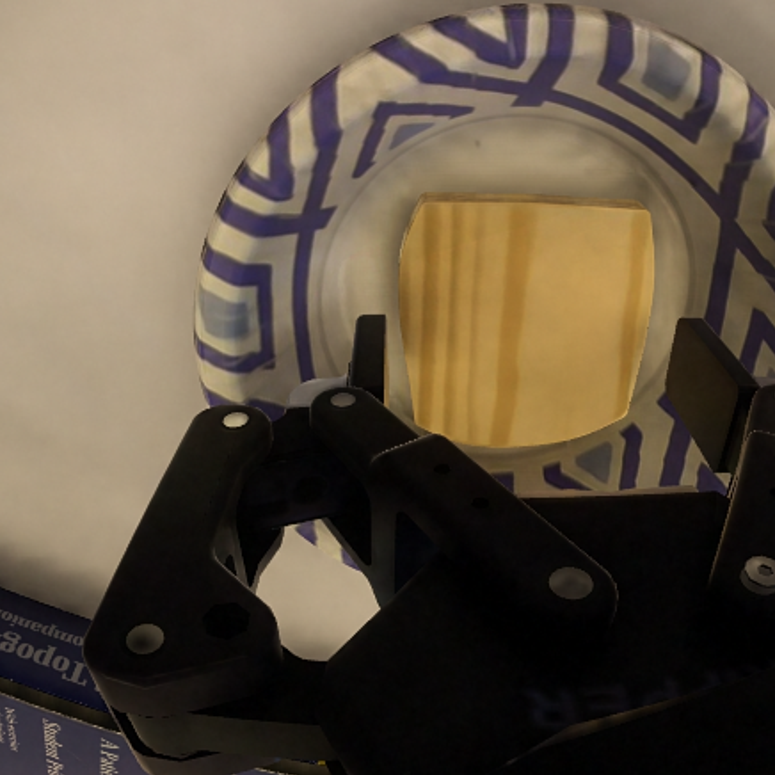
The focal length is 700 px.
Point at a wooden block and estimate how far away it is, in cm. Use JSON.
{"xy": [491, 336], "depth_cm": 17.4}
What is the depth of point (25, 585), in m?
0.24
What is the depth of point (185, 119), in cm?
15.7
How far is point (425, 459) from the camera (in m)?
0.10
